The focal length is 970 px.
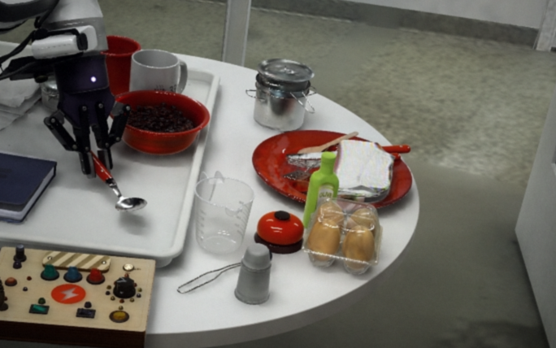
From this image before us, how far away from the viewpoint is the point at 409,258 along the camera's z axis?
2.769m

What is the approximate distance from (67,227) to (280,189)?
0.322 m

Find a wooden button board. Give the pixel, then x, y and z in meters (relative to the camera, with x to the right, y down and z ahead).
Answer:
(88, 315), at (-0.219, 0.163, 1.124)

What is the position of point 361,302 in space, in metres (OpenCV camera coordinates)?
(0.219, 0.337, 2.548)

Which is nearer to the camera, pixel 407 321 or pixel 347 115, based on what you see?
pixel 347 115

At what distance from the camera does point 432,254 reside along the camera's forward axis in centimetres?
280.0

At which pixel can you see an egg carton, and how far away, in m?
(357, 238), 1.289 m

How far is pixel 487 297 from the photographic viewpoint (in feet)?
8.668

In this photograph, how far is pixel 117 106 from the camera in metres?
1.430

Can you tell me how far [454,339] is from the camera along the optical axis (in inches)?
96.62

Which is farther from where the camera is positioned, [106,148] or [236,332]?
[106,148]

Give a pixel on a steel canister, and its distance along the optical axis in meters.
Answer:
(268, 109), 1.670 meters

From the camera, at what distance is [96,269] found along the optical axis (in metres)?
1.178

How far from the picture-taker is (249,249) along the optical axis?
1.214 m

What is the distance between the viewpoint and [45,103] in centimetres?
162.9

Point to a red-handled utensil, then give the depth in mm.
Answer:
[121,205], 1357 mm

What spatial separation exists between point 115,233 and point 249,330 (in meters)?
0.253

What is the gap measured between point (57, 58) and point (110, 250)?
12.28 inches

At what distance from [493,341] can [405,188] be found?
109.2cm

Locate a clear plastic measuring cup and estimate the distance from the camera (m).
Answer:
(222, 197), 1.354 m

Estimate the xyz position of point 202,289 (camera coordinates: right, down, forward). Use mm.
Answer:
(-97, 148, 1249)

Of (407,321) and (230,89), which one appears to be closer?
(230,89)
